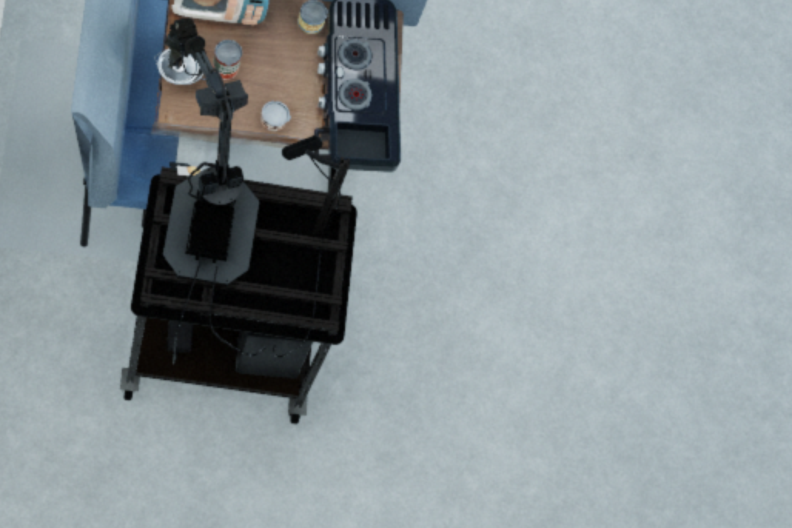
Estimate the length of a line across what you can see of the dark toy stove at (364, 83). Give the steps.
Real size ≈ 18.0 cm
Edge pixels: (325, 81), (399, 85)
Apparent size = √((399 − 325)² + (85 − 81)²) = 74 px
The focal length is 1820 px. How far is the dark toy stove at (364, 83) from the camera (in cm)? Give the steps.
Distance = focal length × real size ÷ apparent size = 1820 × 18.0 ÷ 74 = 442.7 cm
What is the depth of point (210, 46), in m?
4.427
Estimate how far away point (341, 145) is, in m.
4.355
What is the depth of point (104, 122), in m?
4.207
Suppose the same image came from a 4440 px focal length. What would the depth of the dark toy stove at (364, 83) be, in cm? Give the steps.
Distance = focal length × real size ÷ apparent size = 4440 × 18.0 ÷ 74 = 1080.0 cm
